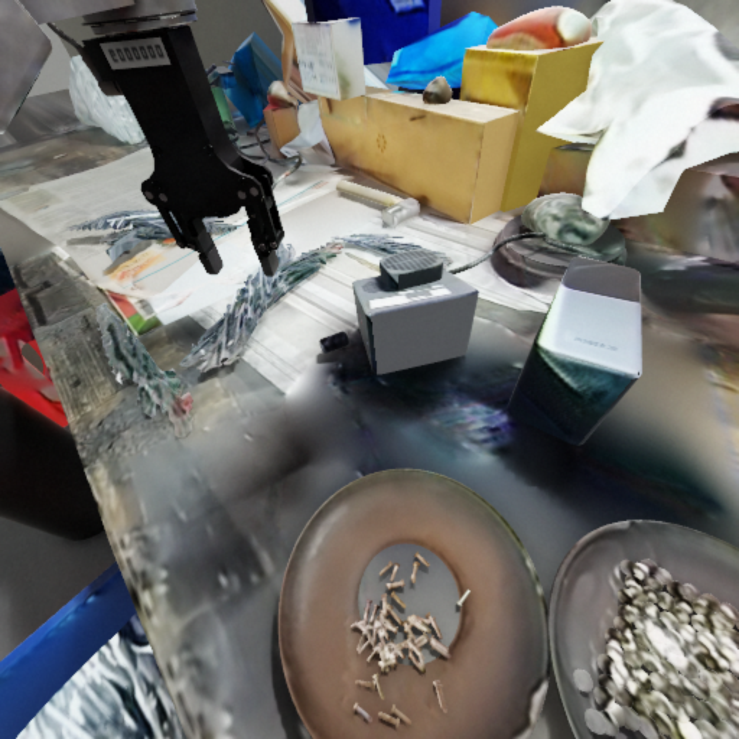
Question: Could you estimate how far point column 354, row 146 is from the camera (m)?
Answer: 0.501 metres

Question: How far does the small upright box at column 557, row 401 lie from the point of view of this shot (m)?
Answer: 0.188 metres

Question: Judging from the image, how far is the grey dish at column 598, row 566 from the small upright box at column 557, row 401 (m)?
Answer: 0.081 metres

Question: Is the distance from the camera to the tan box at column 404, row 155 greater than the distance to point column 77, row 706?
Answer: yes

